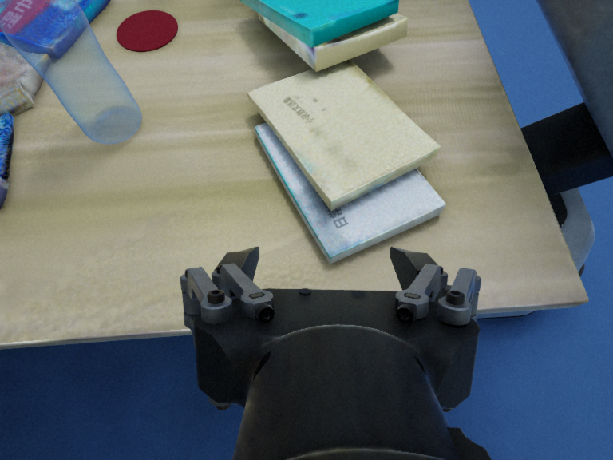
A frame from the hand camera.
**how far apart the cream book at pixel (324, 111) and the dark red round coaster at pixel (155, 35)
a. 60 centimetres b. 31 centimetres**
b. 31 centimetres

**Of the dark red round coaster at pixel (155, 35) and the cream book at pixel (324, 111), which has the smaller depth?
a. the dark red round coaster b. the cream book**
b. the cream book

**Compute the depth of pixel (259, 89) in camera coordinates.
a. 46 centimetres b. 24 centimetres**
a. 46 centimetres

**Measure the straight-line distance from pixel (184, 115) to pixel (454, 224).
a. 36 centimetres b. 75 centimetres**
a. 36 centimetres

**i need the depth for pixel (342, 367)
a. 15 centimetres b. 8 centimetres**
b. 8 centimetres

